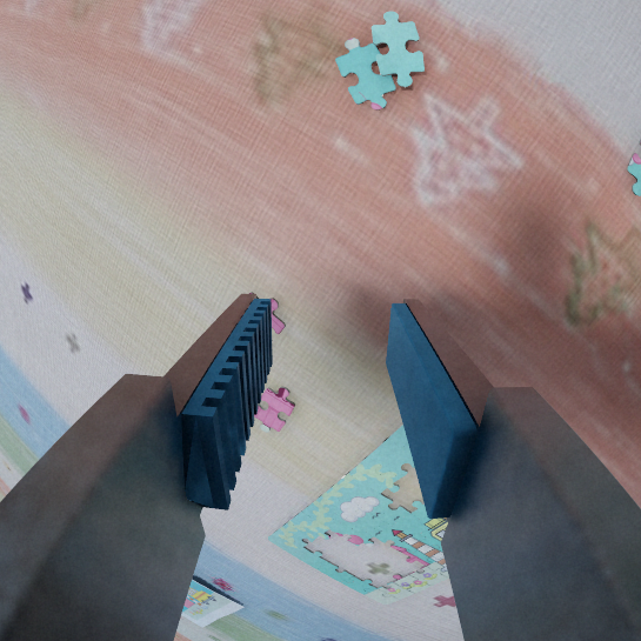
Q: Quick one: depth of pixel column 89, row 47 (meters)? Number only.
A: 0.132
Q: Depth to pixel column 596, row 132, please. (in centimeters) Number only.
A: 9.3
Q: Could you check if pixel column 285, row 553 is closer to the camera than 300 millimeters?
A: Yes
